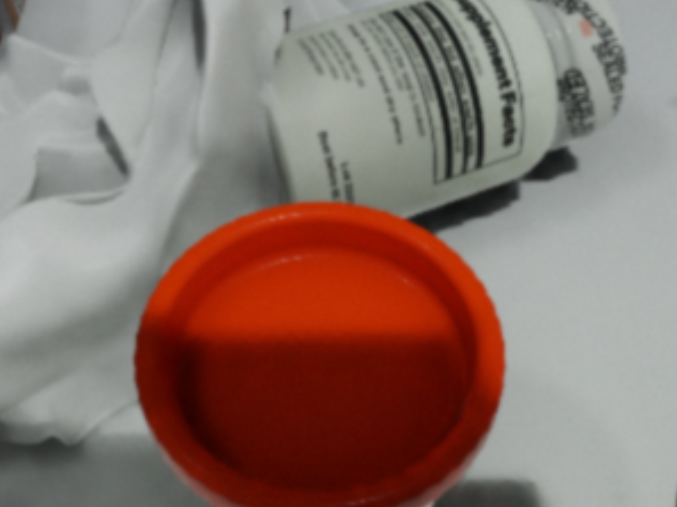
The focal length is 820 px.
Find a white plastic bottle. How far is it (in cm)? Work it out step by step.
Position in the image: (462, 69)
Edges: (381, 4), (439, 206)
Size in pixels = sqrt((439 - 381)^2 + (206 - 4)^2) = 210 px
Actual size: about 4.5 cm
Depth = focal length * actual size / size in pixels = 820 * 4.5 / 210 = 17.6 cm
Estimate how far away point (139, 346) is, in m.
0.113
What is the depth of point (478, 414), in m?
0.105
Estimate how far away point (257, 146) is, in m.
0.161
